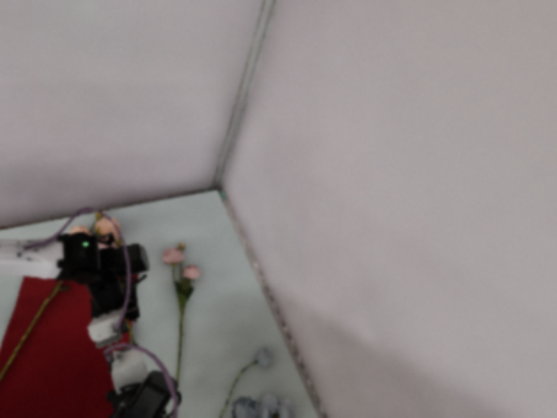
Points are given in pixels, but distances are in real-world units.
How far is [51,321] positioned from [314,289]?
0.660 meters

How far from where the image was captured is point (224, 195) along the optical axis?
1.282 metres

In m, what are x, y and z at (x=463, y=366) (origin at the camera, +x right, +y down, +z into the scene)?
(0.303, 0.258, 0.520)

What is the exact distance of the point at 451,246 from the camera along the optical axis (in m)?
0.496

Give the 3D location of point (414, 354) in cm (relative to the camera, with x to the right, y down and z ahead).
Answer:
(25.8, 27.7, 61.1)

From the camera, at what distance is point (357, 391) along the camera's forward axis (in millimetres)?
801

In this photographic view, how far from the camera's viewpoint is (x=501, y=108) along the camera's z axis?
1.305 ft

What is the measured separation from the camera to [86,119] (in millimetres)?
849

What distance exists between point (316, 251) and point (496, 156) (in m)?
0.489

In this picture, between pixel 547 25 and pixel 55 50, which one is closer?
pixel 547 25

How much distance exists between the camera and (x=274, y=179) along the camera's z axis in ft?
3.089

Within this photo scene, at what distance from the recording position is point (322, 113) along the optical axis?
70.5 cm

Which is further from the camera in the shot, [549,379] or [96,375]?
[96,375]

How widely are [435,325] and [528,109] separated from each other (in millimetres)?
368

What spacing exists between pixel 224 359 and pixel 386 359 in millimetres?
477

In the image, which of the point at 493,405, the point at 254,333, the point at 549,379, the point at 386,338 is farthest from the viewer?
the point at 254,333

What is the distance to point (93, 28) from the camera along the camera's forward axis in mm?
683
